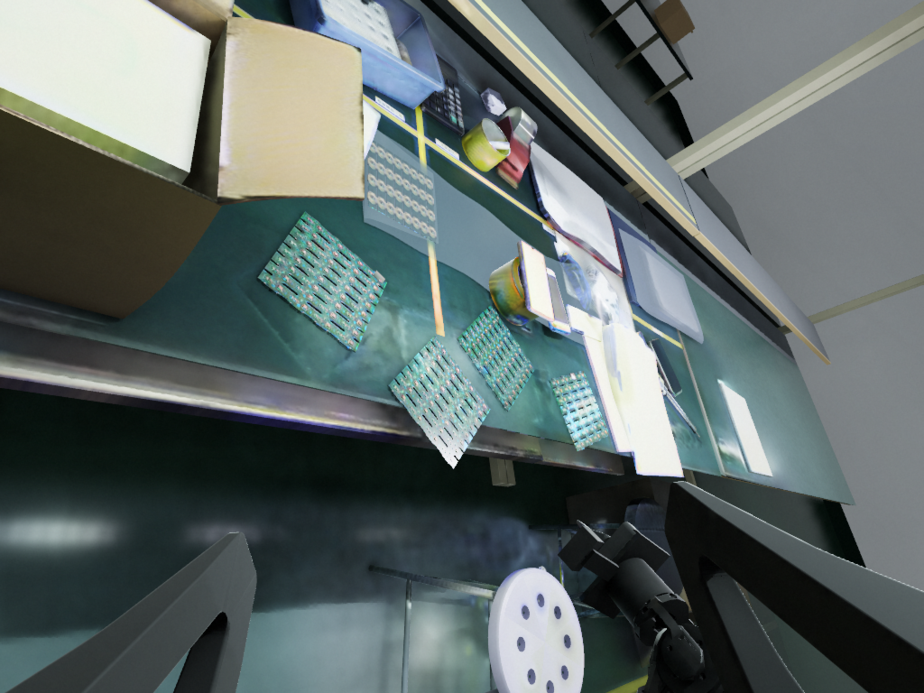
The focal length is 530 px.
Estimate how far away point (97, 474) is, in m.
1.058
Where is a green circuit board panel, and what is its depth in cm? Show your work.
Location: (457, 395)
Edges: (411, 360), (472, 438)
Size in the image = sqrt((472 - 411)**2 + (438 - 360)**2) = 99 px
Real size ~ 13.6 cm
Distance from the camera = focal length * real size / size in the image = 530 * 13.6 / 99 = 72.8 cm
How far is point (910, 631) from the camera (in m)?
0.058
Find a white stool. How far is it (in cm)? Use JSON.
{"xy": [549, 632], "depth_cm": 120.1}
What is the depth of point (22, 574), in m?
0.923
